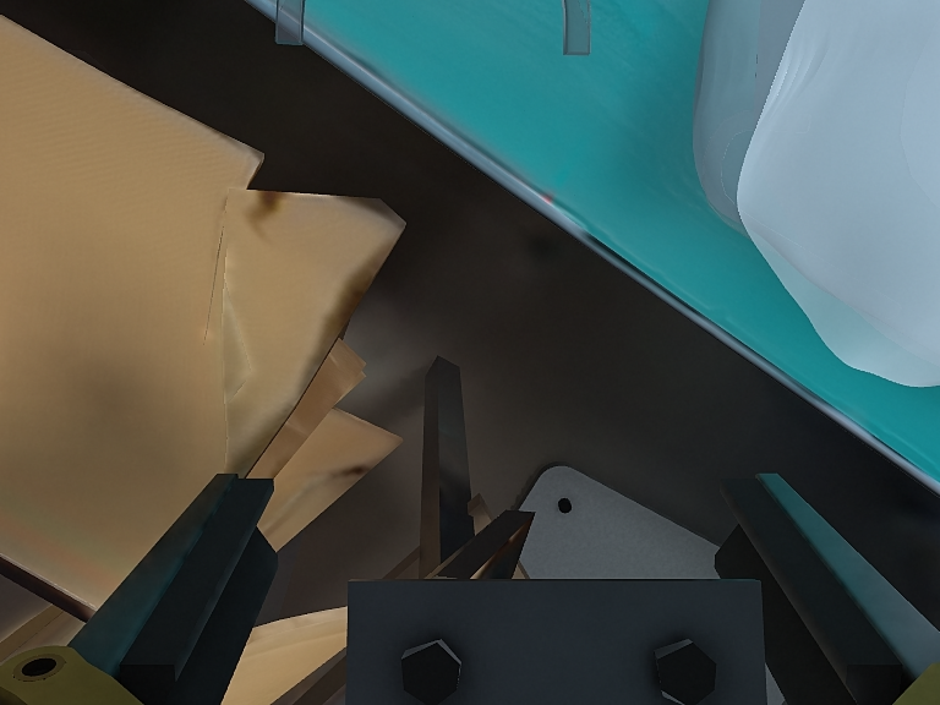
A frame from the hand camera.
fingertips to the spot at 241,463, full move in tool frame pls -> Left 88mm, then down 41mm, then forward 120mm
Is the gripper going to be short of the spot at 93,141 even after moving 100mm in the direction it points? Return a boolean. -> True
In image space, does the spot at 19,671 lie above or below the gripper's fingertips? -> Below
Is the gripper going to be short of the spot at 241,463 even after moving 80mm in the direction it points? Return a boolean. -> True
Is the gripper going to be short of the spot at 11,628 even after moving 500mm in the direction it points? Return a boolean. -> False
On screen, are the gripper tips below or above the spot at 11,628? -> Above
